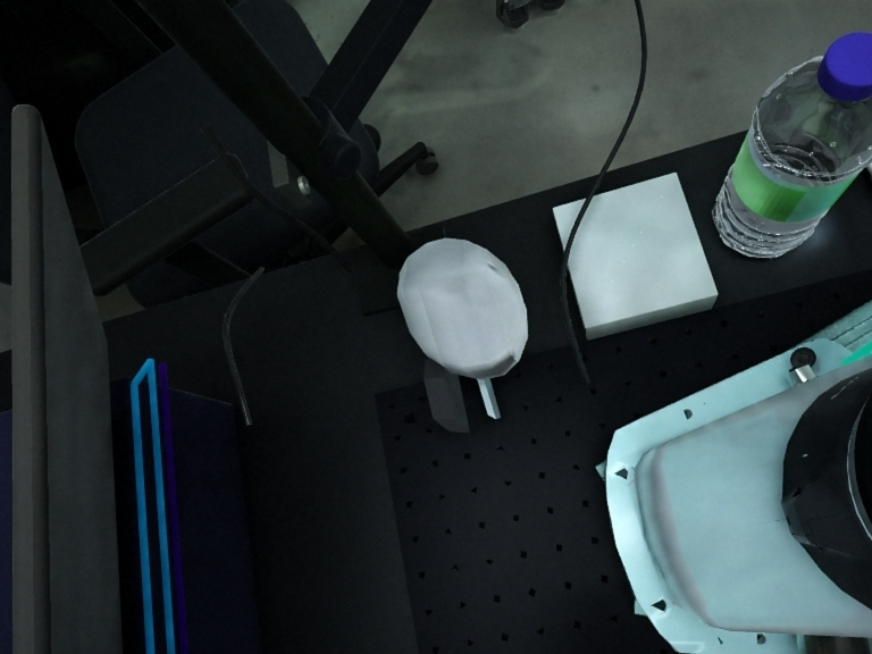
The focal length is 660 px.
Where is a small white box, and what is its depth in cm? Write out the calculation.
Pixel: (637, 282)
Edges: (568, 274), (699, 238)
Size in pixels = √((699 − 568)² + (274 − 238)²) = 136 px
Real size ≈ 9.4 cm
Depth = focal length × real size ÷ size in pixels = 660 × 9.4 ÷ 136 = 45.6 cm
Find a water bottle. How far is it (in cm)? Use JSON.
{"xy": [832, 95], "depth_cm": 32.5}
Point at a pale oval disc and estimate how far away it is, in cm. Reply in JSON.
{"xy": [466, 285], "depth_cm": 39.1}
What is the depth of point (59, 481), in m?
0.217
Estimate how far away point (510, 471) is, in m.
0.488
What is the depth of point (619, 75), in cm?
146.4
